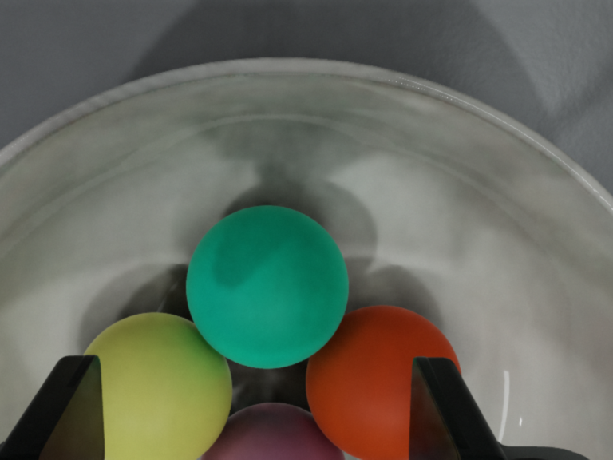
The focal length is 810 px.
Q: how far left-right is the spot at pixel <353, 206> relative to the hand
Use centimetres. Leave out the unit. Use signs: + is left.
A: -2.3
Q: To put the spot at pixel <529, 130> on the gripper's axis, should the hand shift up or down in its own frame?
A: up
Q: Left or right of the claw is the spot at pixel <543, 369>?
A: right
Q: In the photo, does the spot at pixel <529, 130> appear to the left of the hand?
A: No.
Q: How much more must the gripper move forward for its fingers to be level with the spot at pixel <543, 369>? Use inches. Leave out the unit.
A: 2.5
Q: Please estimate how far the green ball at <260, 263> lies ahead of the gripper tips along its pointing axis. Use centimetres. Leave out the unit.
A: 4.3
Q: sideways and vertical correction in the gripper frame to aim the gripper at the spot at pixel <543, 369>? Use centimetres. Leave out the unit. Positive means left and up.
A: (-7.2, -2.0)
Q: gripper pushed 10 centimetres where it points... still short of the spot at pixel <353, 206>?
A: No.
